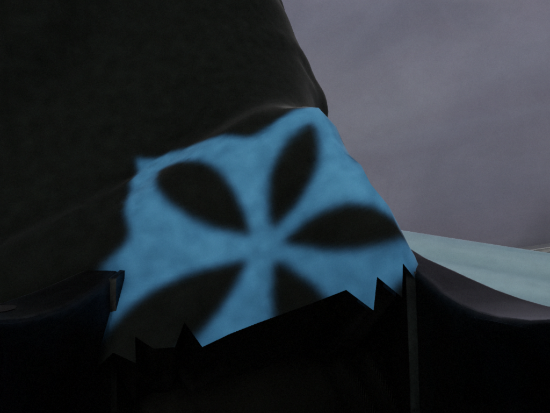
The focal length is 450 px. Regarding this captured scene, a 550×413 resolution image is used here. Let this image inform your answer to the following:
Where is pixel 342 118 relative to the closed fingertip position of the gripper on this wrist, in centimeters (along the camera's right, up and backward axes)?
(10.2, 13.5, -51.9)

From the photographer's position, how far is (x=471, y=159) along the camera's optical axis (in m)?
0.697

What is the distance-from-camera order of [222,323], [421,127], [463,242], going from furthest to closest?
[421,127] > [463,242] > [222,323]

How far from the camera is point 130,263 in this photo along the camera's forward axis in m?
0.102

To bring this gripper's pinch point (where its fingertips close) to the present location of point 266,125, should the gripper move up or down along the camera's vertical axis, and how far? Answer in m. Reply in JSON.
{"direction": "up", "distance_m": 0.026}

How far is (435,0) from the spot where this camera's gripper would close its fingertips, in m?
0.525

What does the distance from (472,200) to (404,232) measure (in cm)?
25.9

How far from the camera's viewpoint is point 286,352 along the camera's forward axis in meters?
0.111

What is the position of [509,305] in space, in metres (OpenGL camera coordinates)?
(0.040, -0.017, -0.077)

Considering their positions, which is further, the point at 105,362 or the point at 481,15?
the point at 481,15

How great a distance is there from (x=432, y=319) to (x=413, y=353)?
1.4cm

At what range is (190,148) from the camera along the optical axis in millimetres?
124

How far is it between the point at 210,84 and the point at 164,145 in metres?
0.026

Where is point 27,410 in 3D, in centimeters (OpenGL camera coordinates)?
(-3.7, -3.1, -6.7)

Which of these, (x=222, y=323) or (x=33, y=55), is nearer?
(x=222, y=323)

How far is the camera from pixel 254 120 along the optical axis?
119mm

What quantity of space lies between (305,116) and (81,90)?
0.264 ft

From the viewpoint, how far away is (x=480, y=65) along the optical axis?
0.603 m

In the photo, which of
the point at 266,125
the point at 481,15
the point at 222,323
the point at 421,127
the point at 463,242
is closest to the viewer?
the point at 222,323

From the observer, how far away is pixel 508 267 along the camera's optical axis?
1.540ft

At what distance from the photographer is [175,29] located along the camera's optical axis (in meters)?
0.156

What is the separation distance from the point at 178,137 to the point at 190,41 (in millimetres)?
40

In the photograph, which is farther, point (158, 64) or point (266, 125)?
point (158, 64)

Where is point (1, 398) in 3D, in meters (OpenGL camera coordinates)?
(-0.037, -0.026, -0.061)

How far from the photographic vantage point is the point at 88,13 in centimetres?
15.0

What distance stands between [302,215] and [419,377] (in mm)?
45

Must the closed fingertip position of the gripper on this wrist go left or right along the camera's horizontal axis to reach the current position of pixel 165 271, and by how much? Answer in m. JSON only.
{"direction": "left", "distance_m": 0.023}
